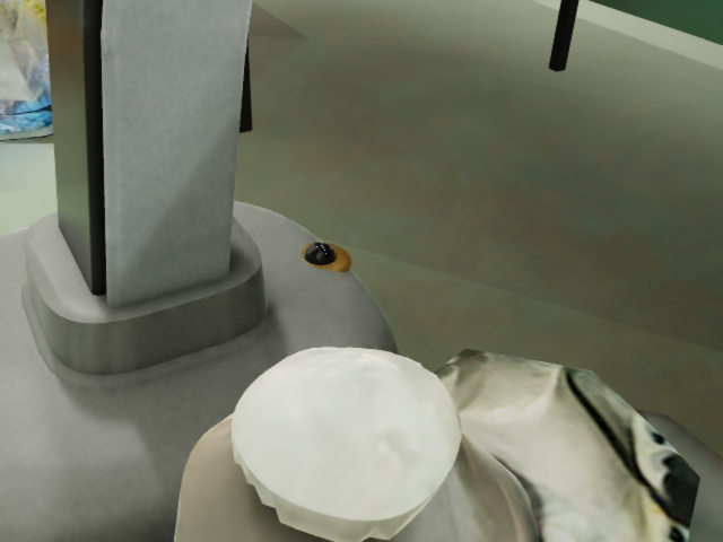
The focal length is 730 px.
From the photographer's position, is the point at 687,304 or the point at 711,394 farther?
the point at 687,304

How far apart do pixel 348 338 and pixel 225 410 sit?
0.537 ft

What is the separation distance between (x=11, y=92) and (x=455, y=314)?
1245mm

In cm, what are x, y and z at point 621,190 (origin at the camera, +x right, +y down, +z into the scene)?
(59.3, -18.4, 166.7)

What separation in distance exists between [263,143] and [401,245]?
1.793ft

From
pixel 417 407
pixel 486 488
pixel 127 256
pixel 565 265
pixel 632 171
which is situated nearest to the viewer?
pixel 417 407

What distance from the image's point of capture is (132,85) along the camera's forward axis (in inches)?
23.27

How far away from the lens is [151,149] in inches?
24.72

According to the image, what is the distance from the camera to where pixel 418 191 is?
1.62 meters

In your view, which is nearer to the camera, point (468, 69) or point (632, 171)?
point (632, 171)

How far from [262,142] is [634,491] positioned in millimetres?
1516

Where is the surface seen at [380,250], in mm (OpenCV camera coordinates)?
(36, -41, 1420)

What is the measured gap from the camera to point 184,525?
35.7cm

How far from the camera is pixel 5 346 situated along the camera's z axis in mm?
751

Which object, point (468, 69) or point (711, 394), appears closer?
point (711, 394)

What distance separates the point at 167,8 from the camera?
1.885ft

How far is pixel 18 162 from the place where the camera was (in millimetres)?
1665

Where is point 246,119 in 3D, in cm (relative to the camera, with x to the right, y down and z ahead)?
(-28.6, -37.9, 182.8)

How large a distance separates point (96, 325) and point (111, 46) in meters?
0.26

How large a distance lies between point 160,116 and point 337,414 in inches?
14.58

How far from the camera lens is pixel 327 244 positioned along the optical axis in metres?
0.91

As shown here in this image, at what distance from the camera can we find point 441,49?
97.00 inches

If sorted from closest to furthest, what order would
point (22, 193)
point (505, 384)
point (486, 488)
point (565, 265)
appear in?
point (486, 488), point (505, 384), point (565, 265), point (22, 193)
